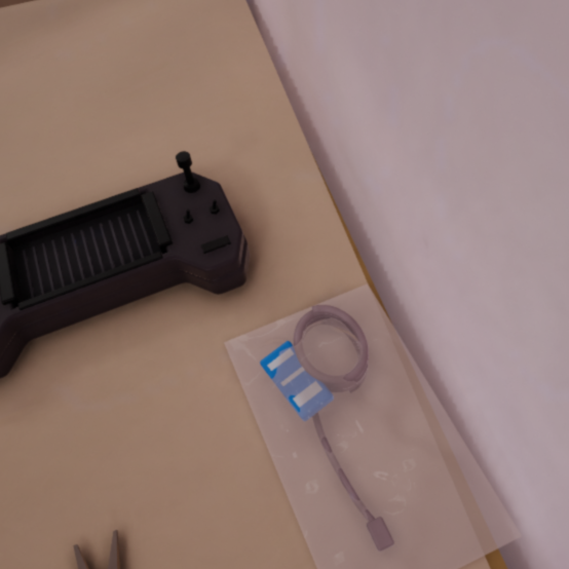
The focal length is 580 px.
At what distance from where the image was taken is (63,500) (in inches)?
13.83

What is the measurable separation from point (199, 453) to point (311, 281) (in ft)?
0.468

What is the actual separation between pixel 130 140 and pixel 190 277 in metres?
0.175

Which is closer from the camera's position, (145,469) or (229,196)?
(145,469)

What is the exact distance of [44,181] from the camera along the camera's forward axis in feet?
1.637

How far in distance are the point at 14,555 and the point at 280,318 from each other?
0.214 meters

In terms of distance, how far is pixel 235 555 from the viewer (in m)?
0.327

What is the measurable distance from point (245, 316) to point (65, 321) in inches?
4.99

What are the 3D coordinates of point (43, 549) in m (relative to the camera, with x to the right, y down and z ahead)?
(-0.139, 0.153, 0.337)

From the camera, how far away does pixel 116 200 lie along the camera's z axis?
432 mm

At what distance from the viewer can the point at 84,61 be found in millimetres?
586

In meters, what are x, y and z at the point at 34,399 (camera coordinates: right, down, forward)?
(-0.167, 0.076, 0.389)

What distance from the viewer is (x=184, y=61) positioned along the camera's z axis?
0.574m

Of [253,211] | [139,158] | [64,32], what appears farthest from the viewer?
[64,32]

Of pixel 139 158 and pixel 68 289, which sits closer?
pixel 68 289

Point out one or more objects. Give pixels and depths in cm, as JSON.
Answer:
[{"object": "clear plastic bag", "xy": [387, 472], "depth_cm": 33.9}, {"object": "dark grey handheld controller", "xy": [209, 240], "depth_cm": 40.8}]

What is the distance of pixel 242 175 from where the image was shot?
484 mm

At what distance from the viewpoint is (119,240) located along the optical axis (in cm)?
42.7
